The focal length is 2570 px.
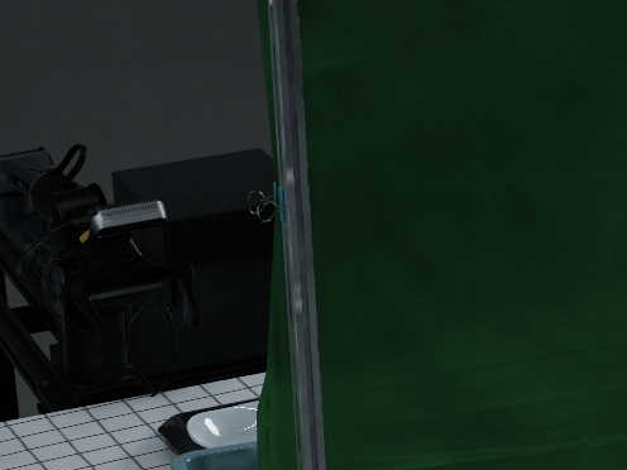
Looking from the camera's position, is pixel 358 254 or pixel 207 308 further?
pixel 207 308

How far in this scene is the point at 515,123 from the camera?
2.252 m

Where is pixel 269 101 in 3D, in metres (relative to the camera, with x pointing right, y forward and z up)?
(-0.036, 2.145, 0.111)

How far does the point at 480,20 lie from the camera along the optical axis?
2.210 meters

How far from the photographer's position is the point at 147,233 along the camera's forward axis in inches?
140.98

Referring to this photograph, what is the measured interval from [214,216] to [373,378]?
1.269m

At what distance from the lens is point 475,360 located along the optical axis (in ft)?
7.567

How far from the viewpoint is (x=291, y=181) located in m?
2.152

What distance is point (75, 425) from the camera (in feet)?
9.555

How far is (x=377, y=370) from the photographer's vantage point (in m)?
2.270

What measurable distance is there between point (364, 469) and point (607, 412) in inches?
9.67

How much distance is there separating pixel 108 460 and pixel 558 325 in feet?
2.230

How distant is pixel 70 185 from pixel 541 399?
0.832 metres

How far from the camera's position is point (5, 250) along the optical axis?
355.6 centimetres

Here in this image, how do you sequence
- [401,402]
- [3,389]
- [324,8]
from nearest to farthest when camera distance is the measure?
[324,8] → [401,402] → [3,389]

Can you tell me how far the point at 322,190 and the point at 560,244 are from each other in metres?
0.247

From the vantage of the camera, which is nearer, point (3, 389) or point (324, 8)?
point (324, 8)

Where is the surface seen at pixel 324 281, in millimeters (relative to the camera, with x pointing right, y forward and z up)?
(9, 2218, -40)

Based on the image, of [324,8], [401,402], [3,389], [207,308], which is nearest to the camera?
[324,8]

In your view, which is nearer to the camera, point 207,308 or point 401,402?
point 401,402

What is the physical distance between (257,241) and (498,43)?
4.457 ft

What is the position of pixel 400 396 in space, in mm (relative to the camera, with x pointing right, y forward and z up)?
(77, 2286, -144)

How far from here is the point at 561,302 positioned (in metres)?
2.324
